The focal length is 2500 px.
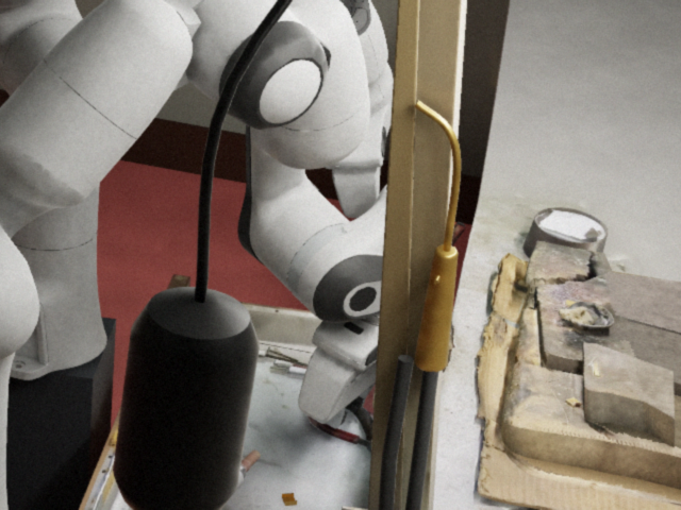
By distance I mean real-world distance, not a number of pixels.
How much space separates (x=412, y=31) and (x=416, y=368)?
0.296m

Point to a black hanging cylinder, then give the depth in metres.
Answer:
(213, 390), 1.625 metres

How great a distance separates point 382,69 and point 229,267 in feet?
6.599

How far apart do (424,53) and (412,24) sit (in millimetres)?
26

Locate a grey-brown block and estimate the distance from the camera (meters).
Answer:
[632, 381], 2.379 meters

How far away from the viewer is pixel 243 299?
453.5 cm

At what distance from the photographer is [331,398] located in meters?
2.646

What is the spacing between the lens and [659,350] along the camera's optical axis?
2.484m

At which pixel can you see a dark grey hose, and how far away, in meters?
(396, 400), 1.907 meters

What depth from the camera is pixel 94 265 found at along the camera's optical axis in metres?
2.749

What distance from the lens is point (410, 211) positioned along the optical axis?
184.4 centimetres

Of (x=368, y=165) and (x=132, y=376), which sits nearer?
(x=132, y=376)

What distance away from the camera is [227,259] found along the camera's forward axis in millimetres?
4656

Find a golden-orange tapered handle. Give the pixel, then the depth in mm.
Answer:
(436,340), 1873 mm

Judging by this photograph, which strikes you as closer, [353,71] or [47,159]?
[47,159]

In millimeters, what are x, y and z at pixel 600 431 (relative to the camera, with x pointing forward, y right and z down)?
(2350, 245, 167)

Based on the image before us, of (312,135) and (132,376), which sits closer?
(132,376)

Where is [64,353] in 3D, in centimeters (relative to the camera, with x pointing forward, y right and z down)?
(274.3, -30.3, 10.8)

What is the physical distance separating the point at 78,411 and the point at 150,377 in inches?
45.28

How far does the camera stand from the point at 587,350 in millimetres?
2423

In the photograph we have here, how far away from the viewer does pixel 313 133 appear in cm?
237.8
